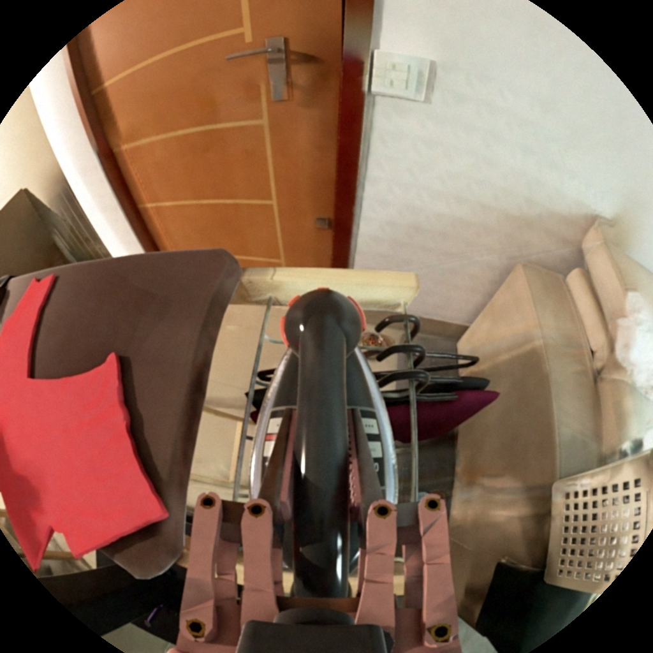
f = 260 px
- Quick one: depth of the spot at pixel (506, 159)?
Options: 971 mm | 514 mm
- 514 mm
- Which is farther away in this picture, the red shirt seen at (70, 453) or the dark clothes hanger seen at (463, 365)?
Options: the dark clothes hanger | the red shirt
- the dark clothes hanger
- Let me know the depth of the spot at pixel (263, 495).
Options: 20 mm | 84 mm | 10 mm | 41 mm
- 84 mm
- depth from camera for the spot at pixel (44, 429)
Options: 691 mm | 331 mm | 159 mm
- 159 mm
